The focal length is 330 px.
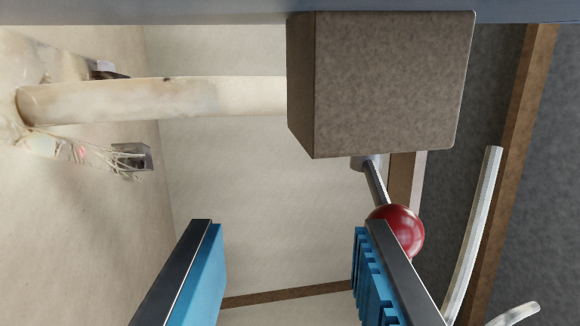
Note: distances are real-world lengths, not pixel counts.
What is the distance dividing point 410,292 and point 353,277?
0.03 metres

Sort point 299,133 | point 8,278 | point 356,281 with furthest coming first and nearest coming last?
point 8,278 → point 299,133 → point 356,281

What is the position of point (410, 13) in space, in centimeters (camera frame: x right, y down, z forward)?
(6.8, -8.5, 18.5)

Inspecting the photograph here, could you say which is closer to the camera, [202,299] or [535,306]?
[202,299]

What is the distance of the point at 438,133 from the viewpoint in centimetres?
21.5

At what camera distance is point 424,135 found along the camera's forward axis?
0.701ft

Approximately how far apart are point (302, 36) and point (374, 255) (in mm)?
163

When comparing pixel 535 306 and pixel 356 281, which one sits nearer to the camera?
pixel 356 281

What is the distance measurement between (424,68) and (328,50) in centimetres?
6.2

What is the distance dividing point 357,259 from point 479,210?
17.4cm

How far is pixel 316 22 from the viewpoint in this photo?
0.18 m

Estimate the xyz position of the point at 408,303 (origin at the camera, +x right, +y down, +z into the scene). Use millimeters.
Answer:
(23, 27, 63)

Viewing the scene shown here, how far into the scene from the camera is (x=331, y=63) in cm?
18.6

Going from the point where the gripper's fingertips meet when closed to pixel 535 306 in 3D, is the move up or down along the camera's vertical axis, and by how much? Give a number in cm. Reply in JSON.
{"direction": "down", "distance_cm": 8.1}

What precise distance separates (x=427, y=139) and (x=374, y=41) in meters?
0.07

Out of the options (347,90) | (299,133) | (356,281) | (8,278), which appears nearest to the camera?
(356,281)

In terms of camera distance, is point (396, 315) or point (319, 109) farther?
point (319, 109)

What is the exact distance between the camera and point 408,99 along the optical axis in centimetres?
20.3

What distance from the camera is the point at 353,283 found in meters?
0.09

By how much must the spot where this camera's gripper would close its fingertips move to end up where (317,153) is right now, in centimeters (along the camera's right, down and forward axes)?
(1.8, -3.3, 10.7)

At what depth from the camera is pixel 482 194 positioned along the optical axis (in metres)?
0.22

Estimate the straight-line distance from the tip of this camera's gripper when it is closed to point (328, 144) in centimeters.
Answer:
11.5

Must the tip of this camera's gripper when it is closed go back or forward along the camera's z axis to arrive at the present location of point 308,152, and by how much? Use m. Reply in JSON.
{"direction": "forward", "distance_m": 0.118}

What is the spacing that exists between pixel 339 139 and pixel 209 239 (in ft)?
0.44

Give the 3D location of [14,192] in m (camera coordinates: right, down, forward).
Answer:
(-1.326, 0.144, 1.574)

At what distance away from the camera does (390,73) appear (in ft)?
0.64

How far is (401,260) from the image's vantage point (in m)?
0.08
